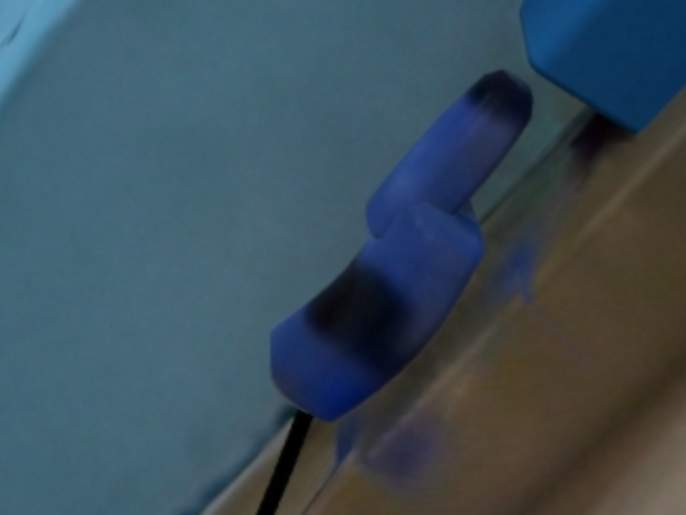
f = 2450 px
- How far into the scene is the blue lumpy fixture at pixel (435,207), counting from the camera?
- 20.5 in.
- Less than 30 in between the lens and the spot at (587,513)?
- Yep.
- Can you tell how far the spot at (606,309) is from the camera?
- 20.9 in.
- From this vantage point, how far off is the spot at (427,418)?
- 21.6 in.
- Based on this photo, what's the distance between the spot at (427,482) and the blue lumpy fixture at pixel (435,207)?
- 2.9 in.
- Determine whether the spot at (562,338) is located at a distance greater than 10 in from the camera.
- Yep.
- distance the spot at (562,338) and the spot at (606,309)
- 0.5 in.
